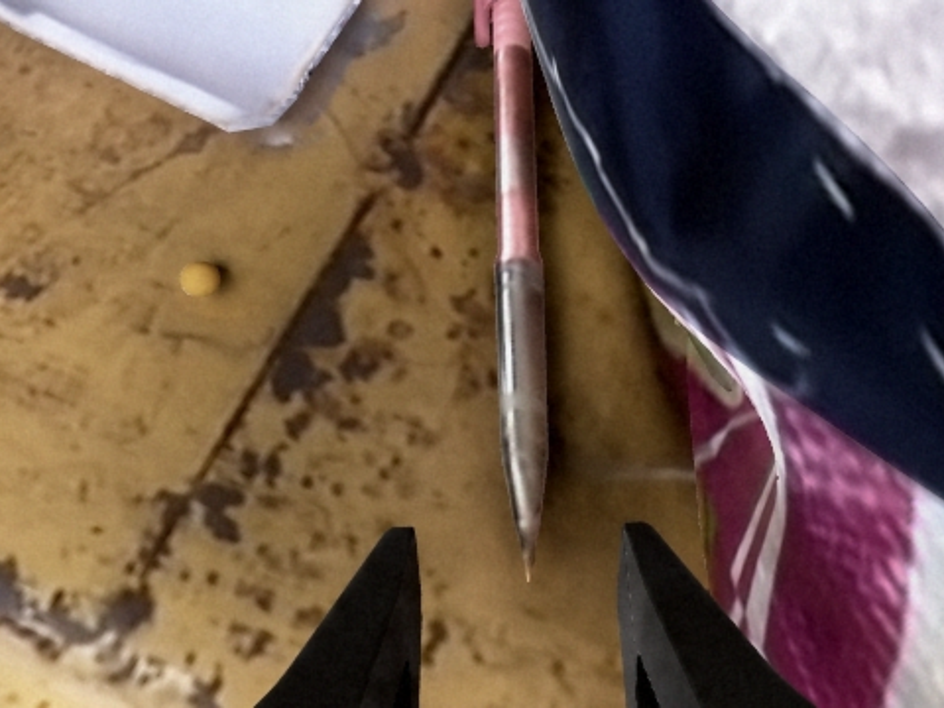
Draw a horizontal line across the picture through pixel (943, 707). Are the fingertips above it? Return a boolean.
true
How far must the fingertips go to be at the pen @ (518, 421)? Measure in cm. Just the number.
3.3
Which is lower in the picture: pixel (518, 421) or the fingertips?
the fingertips
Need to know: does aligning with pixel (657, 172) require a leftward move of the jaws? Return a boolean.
false
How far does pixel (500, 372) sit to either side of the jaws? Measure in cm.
0.2 left
